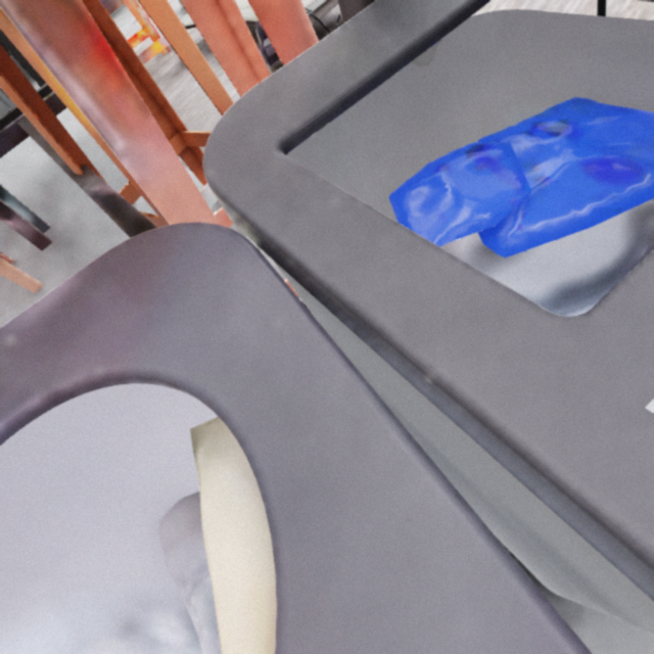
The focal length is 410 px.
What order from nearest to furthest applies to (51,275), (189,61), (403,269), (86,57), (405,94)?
(403,269) → (405,94) → (86,57) → (189,61) → (51,275)

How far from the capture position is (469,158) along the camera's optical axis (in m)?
0.290

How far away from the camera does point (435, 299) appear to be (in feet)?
0.488

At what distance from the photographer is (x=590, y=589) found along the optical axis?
231 millimetres

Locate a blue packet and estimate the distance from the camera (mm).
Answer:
[503, 191], 268 mm

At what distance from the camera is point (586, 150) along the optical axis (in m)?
0.271

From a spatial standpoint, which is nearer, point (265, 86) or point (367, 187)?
point (265, 86)

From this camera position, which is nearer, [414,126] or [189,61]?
[414,126]

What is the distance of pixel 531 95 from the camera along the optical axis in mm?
345

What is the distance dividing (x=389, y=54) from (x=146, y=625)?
1.564ft

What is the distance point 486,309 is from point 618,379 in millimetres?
42

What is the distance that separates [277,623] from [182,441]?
26.6 cm

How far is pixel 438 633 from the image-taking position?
10.4 centimetres

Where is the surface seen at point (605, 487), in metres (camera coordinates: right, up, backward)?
(0.069, -0.040, -0.103)

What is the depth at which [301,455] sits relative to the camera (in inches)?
5.56

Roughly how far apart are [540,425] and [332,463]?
0.209 feet

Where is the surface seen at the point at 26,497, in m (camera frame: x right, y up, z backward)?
(-0.223, -0.126, -0.306)

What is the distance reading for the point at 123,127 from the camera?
41.8 cm
